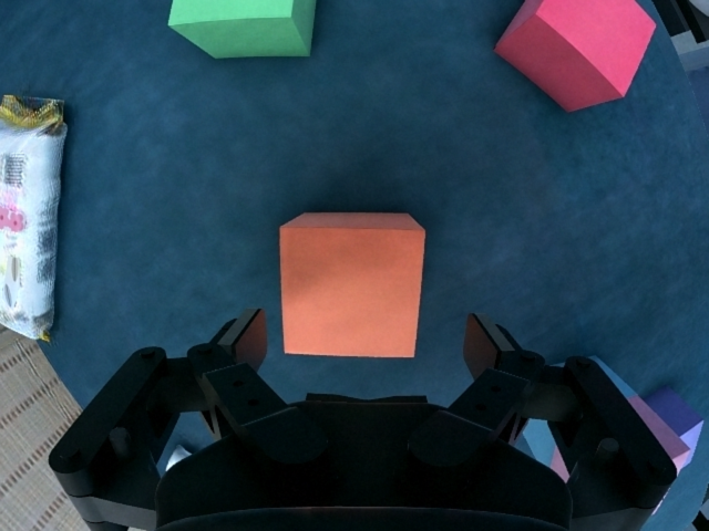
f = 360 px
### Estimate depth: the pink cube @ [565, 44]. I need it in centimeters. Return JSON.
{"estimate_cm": 14.9}

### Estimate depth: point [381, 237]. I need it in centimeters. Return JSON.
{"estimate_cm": 17.5}

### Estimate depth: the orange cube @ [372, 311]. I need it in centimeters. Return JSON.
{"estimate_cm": 18.4}

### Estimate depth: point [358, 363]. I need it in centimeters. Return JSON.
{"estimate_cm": 26.9}

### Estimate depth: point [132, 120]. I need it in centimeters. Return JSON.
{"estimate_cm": 22.5}

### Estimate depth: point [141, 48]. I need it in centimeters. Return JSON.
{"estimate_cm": 21.1}

